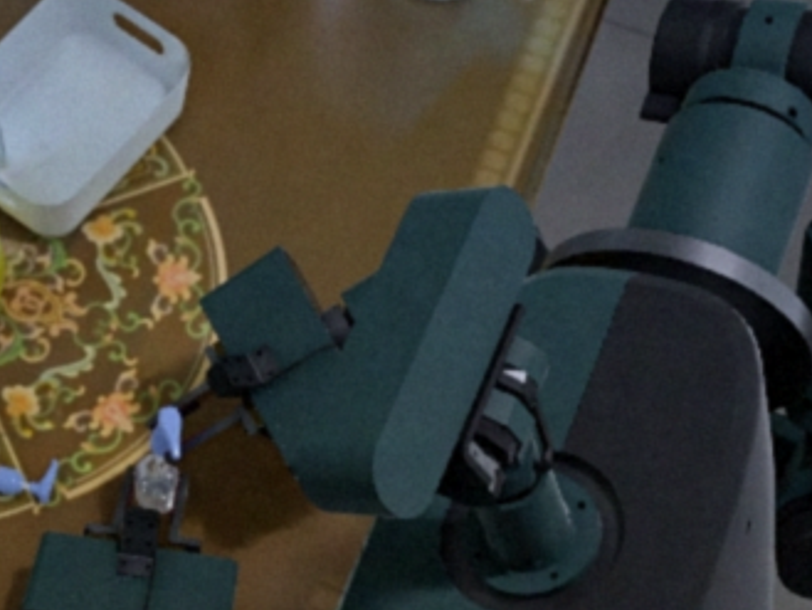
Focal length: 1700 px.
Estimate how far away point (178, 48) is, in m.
1.47
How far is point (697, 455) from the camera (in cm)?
82.8
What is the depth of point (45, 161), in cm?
148.5
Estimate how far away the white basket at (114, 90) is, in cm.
142.9
